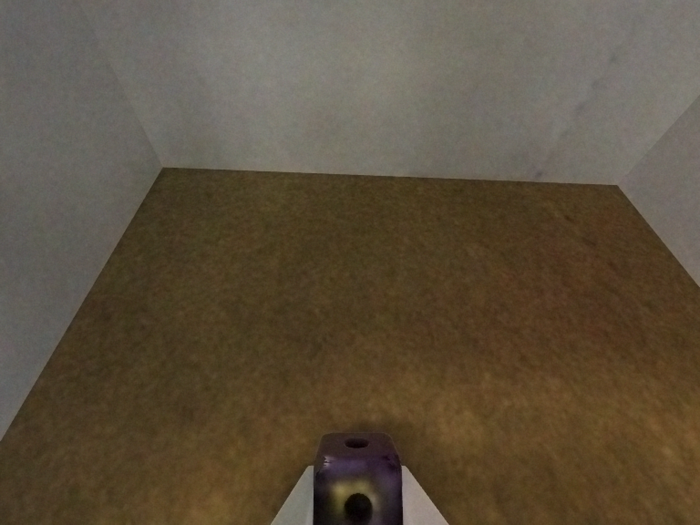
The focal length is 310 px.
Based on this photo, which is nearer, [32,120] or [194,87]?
[32,120]

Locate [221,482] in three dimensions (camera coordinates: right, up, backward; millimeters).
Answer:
(-67, -115, -163)

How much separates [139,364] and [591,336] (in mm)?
309

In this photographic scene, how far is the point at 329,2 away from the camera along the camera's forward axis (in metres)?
0.21

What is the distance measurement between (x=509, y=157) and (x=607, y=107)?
0.267ft

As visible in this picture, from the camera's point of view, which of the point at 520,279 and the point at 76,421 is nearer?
the point at 76,421

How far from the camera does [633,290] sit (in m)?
0.25

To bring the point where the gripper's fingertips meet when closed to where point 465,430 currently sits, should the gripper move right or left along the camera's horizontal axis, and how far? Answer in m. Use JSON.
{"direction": "right", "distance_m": 0.065}

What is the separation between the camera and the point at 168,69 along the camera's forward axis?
244 mm

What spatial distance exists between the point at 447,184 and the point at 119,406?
0.32 meters

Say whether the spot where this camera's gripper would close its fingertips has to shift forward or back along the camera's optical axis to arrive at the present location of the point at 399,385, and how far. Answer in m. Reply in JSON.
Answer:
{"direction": "forward", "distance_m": 0.059}

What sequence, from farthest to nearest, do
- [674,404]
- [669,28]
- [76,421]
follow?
[669,28], [674,404], [76,421]

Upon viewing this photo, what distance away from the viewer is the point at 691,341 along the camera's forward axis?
0.23m

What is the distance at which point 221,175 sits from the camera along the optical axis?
0.31 metres

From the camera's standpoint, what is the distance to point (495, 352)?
0.700ft

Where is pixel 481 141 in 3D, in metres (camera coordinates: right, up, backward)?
(0.124, 0.114, -0.294)

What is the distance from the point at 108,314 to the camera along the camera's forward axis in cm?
21.6

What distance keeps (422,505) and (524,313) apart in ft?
0.56

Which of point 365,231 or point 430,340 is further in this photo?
point 365,231

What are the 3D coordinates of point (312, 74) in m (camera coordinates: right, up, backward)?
(-0.030, 0.149, -0.247)

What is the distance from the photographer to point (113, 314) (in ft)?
0.71

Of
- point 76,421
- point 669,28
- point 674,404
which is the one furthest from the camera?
point 669,28

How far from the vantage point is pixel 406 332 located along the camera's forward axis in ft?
0.72

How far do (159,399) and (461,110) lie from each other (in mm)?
312

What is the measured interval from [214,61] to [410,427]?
0.963ft

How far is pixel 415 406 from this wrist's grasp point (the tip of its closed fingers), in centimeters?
6.4

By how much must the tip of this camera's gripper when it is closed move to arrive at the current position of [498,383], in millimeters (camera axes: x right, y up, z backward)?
(92, 21, -62)
